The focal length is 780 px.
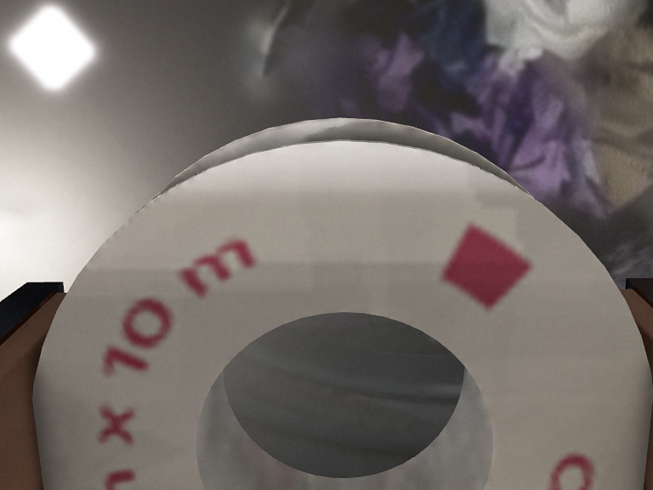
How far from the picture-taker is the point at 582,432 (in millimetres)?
66

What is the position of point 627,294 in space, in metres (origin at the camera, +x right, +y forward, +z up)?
(0.030, 0.077, -0.005)

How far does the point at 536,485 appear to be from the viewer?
0.07 m

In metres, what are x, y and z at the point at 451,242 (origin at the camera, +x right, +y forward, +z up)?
(0.010, 0.062, 0.000)

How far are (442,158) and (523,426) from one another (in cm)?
2.4

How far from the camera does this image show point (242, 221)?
0.06 meters

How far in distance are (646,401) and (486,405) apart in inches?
0.54

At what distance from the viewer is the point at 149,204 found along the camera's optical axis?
0.06 metres

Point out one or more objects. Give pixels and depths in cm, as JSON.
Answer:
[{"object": "white thread tape spool", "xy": [179, 286], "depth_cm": 6.3}]

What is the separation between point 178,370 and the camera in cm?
6.5

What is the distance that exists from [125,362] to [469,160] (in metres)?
0.04

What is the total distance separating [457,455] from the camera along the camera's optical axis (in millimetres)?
78

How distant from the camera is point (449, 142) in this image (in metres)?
0.07

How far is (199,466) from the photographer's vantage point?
0.224 ft
